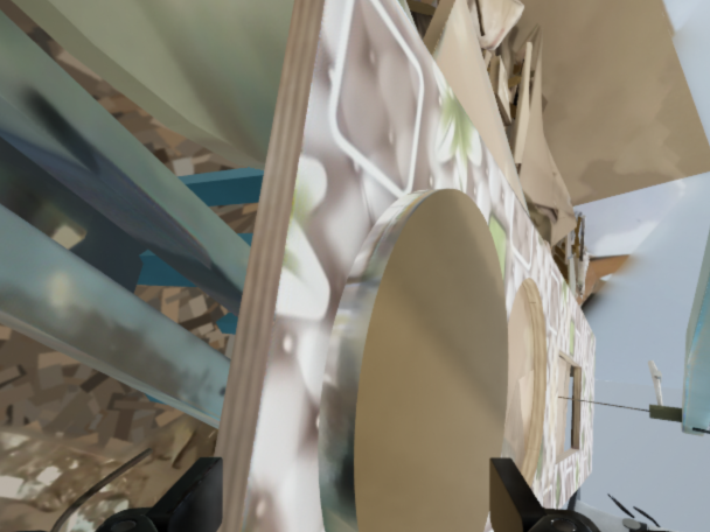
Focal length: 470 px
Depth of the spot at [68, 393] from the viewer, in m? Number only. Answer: 1.062
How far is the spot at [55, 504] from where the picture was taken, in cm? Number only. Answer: 105.9
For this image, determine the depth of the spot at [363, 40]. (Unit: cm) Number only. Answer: 22.9
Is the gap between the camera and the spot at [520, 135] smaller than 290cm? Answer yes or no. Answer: Yes
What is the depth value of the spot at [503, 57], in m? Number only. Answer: 1.419
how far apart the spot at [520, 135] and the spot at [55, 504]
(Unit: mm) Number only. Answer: 1486
